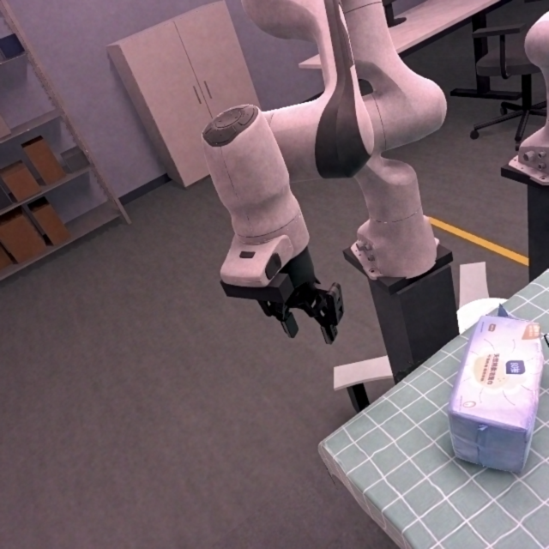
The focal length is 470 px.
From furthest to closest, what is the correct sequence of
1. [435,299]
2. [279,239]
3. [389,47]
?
[435,299] > [389,47] > [279,239]

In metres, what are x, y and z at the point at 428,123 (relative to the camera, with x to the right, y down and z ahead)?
(0.282, -0.277, 0.862)

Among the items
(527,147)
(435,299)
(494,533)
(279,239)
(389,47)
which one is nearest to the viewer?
(279,239)

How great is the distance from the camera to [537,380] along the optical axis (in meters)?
0.66

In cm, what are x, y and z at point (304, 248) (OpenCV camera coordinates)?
(3.7, -3.3, 59.2)

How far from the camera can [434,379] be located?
2.712 feet

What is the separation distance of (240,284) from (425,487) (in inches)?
16.23

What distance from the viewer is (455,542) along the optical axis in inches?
24.21

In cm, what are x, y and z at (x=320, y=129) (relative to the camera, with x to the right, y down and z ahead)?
(5.3, -16.8, 54.7)

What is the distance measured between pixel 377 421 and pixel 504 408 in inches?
8.73

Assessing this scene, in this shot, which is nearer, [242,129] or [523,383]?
[242,129]

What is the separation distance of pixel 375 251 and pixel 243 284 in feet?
1.77

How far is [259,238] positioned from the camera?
563 mm

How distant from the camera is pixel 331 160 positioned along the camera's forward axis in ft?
1.83

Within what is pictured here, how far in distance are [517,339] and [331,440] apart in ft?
1.11

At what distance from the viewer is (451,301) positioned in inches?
43.65

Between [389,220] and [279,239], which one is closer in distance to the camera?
[279,239]

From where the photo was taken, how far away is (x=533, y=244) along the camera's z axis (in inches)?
51.88

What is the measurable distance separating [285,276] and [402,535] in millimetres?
405

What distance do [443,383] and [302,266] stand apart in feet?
1.26

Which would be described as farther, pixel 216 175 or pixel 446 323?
pixel 446 323

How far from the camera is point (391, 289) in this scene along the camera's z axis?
103.2cm

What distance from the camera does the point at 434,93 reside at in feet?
2.78
